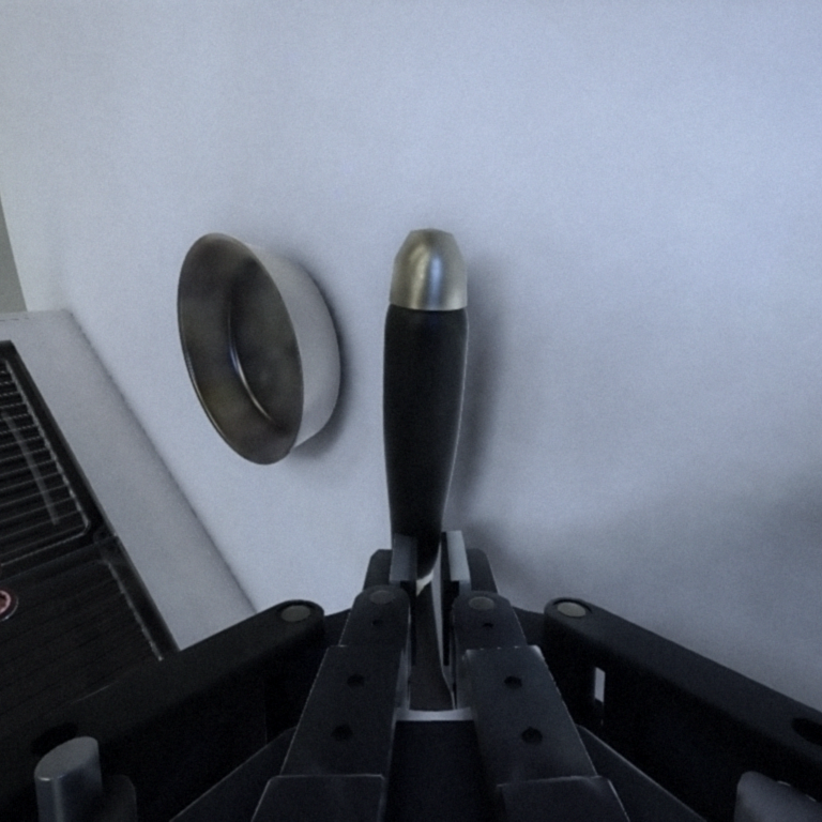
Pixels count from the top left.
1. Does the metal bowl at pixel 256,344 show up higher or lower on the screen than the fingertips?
higher
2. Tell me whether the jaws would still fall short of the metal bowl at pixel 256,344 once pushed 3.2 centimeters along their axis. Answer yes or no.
yes
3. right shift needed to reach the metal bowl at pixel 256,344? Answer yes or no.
no
